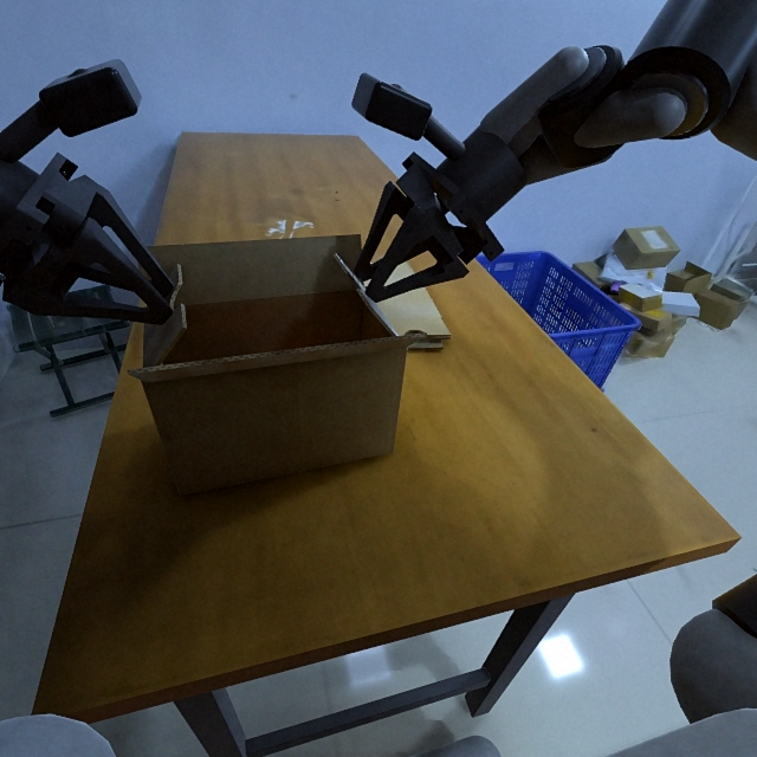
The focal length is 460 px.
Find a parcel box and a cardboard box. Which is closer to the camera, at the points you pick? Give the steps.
Parcel box: pixel (653, 332), depth ≈ 190.6 cm
Cardboard box: pixel (264, 394), depth ≈ 35.5 cm
Depths: 35.5 < 190.6
Closer to the camera: cardboard box
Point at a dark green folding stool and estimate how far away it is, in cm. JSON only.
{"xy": [43, 335], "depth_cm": 132.8}
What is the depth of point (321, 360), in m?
0.351
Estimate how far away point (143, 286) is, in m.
0.301
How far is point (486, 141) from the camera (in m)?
0.325
